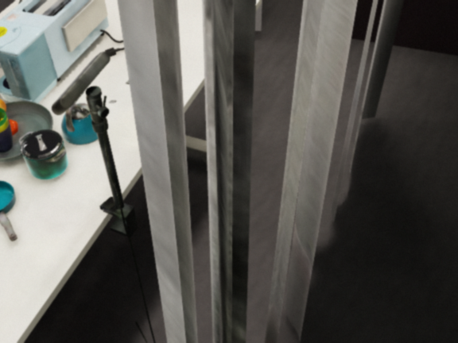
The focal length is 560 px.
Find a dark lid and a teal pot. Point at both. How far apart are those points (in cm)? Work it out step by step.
Dark lid: at (41, 140), depth ≈ 144.6 cm
Teal pot: at (38, 168), depth ≈ 145.0 cm
Offset across the image ≈ 7.3 cm
Depth offset = 145.0 − 144.6 = 0.4 cm
Distance = √(offset across the image² + depth offset²) = √(7.3² + 0.4²) = 7.3 cm
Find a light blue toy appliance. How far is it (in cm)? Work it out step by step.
Position in the image: (49, 53)
Opposite edges: (12, 9), (70, 65)
Span in pixels = √((70 − 12)² + (65 − 9)²) = 81 px
Real span ≈ 24.2 cm
Distance = focal length × real span ÷ span in pixels = 560 × 24.2 ÷ 81 = 167.3 cm
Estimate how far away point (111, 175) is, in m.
1.248
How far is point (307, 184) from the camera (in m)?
1.407
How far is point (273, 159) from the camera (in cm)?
252.0
